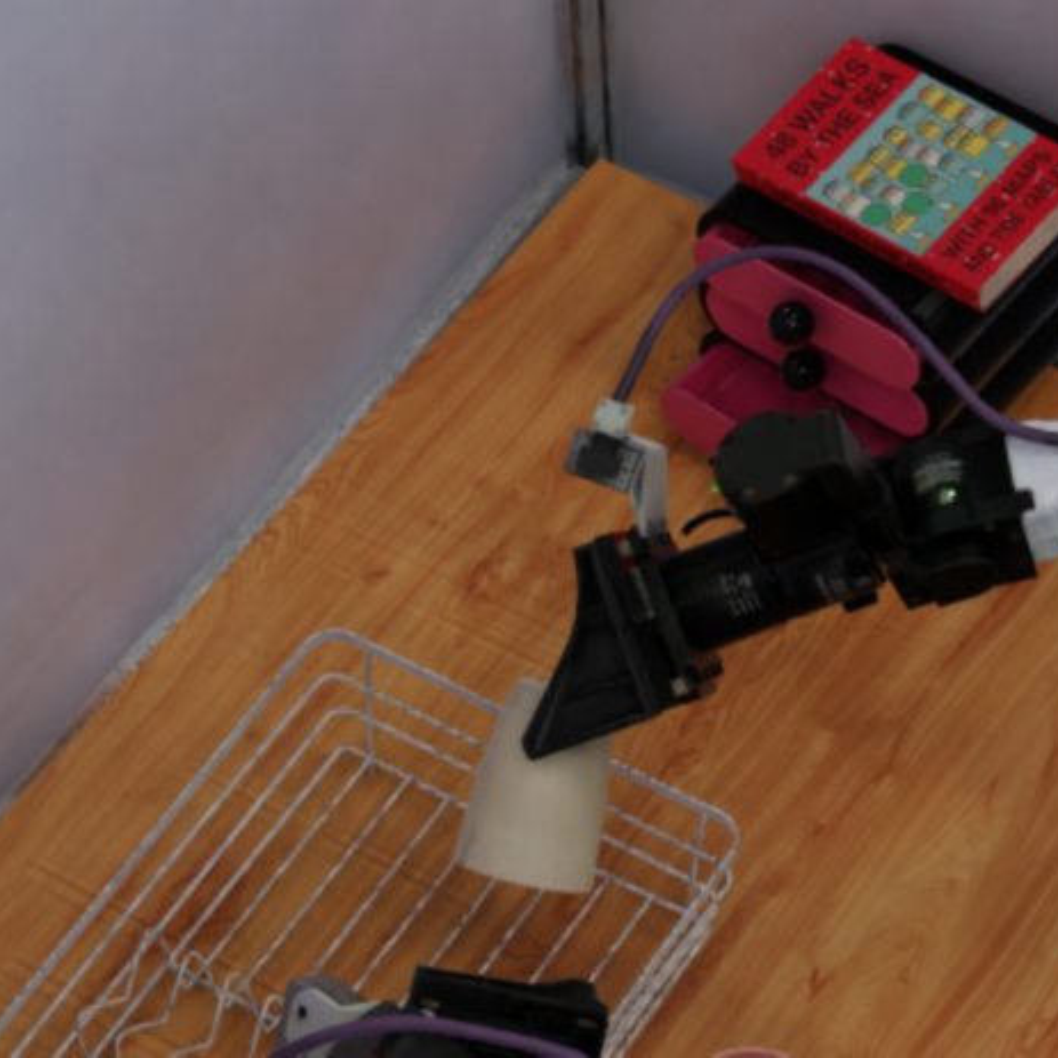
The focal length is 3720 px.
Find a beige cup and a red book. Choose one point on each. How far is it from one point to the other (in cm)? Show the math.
Beige cup: at (515, 794), depth ≈ 201.2 cm
Red book: at (974, 218), depth ≈ 236.6 cm
Gap across the image ≈ 45.1 cm
Depth gap = 236.6 − 201.2 = 35.4 cm
Straight-line distance = √(gap across the image² + depth gap²) = √(45.1² + 35.4²) = 57.3 cm
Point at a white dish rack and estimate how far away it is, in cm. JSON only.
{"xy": [417, 672], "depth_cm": 228.6}
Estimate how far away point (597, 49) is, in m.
2.652
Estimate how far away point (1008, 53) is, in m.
2.450
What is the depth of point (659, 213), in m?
2.671
